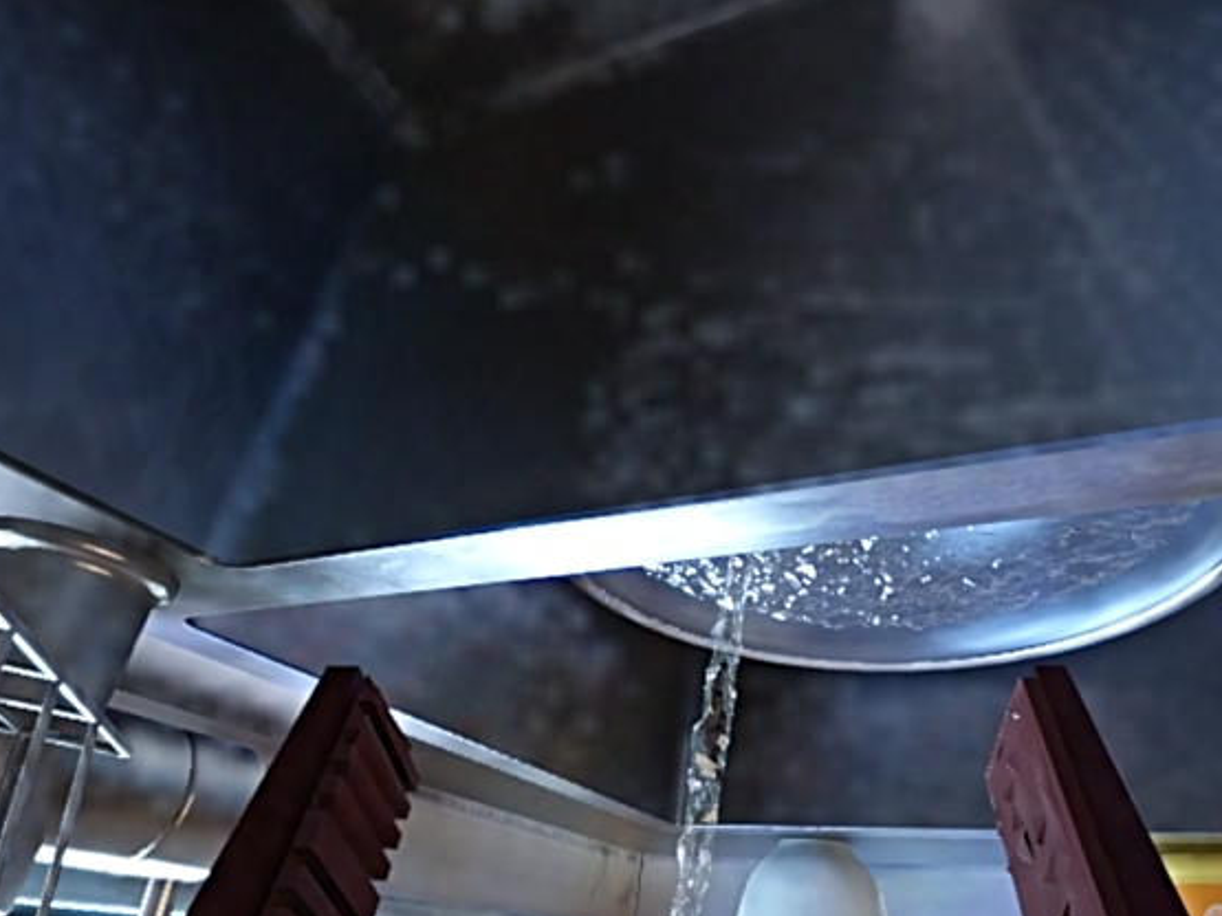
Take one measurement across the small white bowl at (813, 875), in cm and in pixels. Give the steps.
True span ≈ 9.5 cm
Edges: (746, 883), (882, 896)
Apparent span = √((882 − 746)² + (896 − 883)²) = 137 px
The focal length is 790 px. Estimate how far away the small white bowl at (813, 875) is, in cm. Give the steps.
Distance from the camera = focal length × true span ÷ apparent span = 790 × 9.5 ÷ 137 = 54.8 cm
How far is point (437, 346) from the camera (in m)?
0.234
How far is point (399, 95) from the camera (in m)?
0.295
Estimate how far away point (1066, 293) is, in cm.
15.9
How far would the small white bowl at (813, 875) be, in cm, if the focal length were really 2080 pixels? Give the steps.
Distance from the camera = focal length × true span ÷ apparent span = 2080 × 9.5 ÷ 137 = 144.2 cm
